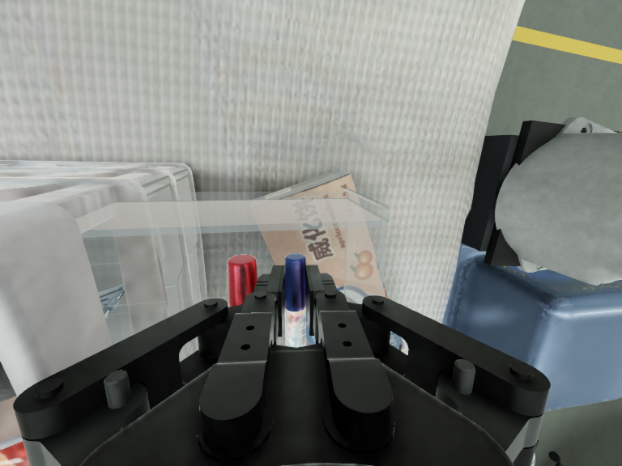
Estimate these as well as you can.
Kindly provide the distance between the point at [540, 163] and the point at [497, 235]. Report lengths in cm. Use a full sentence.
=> Measured point to point, the point at [540, 163] and the point at [497, 235] are 8.9 centimetres apart.
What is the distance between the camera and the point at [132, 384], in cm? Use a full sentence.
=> From the viewpoint of this photo, the point at [132, 384] is 7.6 centimetres away.
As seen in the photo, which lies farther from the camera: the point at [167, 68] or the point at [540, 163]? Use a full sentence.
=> Comparing the point at [167, 68] with the point at [540, 163], the object at greater depth is the point at [540, 163].
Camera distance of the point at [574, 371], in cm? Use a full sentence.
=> In this image, the depth of the point at [574, 371] is roughly 40.8 centimetres.
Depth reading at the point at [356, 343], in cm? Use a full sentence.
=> The point at [356, 343] appears at a camera distance of 7.5 centimetres.
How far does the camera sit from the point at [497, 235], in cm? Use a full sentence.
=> From the viewpoint of this photo, the point at [497, 235] is 33.7 centimetres away.
